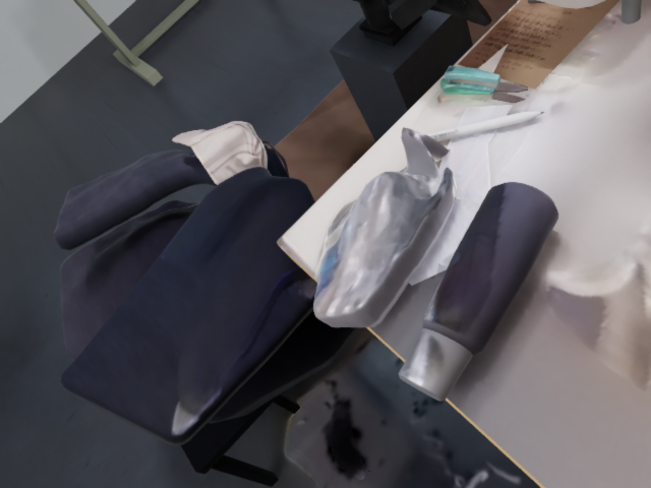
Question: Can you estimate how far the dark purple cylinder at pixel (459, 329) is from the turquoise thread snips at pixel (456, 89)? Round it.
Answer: Approximately 13 in.

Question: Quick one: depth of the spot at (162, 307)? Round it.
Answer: Maybe 26 in.

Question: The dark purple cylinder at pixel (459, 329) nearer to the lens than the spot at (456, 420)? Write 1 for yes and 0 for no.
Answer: 1

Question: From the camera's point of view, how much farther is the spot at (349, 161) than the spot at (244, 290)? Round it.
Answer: by 16 in

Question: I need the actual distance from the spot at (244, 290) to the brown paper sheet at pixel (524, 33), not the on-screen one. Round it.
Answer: About 18 in, straight-line.

